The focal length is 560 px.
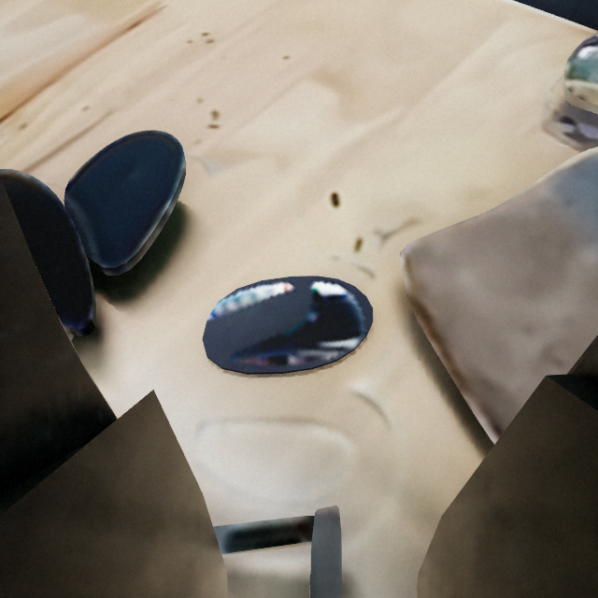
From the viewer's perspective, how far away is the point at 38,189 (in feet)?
0.472

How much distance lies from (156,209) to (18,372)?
4.52 inches

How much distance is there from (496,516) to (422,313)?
0.271 feet

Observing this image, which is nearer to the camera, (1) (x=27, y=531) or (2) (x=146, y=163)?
(1) (x=27, y=531)

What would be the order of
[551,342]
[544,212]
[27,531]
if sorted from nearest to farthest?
[27,531]
[551,342]
[544,212]

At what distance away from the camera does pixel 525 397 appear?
0.116 m

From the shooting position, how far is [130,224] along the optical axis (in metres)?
0.140

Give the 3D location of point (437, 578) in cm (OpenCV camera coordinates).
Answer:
(1.8, 3.6, 7.2)

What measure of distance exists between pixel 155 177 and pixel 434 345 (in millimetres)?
81

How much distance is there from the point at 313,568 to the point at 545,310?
7.4cm

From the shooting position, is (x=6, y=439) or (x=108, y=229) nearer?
(x=6, y=439)

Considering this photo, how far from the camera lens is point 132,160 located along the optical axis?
150 mm

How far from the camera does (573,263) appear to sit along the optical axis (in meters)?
0.130

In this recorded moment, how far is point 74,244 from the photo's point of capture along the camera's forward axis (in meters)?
0.133

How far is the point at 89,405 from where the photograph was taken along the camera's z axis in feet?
0.132

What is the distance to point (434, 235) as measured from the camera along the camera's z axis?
0.141 m

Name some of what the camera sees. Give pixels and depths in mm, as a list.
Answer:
- dark flat disc [125,204]: 144 mm
- metal belt buckle [317,525]: 95 mm

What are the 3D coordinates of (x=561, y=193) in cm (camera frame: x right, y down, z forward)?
(6.7, -2.7, 14.5)
